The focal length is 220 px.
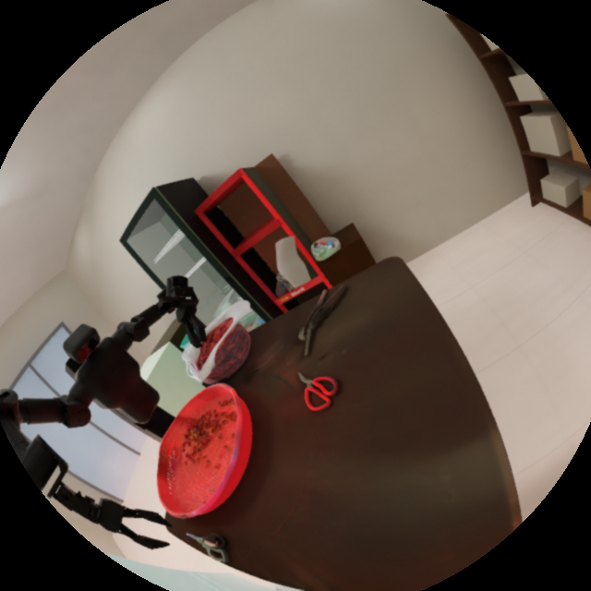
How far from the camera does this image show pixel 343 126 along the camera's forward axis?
1304mm

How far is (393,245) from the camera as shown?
1.806 meters

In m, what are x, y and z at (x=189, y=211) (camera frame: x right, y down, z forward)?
(-0.728, -0.575, 1.331)

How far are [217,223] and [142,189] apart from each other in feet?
3.365

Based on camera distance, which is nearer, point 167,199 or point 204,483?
point 204,483

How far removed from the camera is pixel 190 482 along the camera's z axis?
0.487m

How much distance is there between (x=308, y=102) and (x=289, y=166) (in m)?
0.556

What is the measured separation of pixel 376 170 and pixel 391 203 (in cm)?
30.8

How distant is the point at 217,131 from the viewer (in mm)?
1365

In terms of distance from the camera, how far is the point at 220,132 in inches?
53.95

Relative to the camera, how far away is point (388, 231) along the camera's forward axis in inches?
68.61

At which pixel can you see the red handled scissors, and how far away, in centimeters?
(320,386), 53.9 centimeters

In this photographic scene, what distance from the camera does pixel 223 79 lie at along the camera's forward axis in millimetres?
1094

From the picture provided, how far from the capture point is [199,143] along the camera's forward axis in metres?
1.419

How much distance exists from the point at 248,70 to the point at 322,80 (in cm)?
58.4

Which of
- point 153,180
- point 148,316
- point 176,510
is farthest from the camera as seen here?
point 153,180

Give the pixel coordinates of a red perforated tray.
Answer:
[191,476]

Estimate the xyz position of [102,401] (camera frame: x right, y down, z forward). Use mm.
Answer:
(-728, 398, 538)

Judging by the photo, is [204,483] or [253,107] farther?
[253,107]

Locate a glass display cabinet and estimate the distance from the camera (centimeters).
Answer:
[180,199], 129.1 centimeters
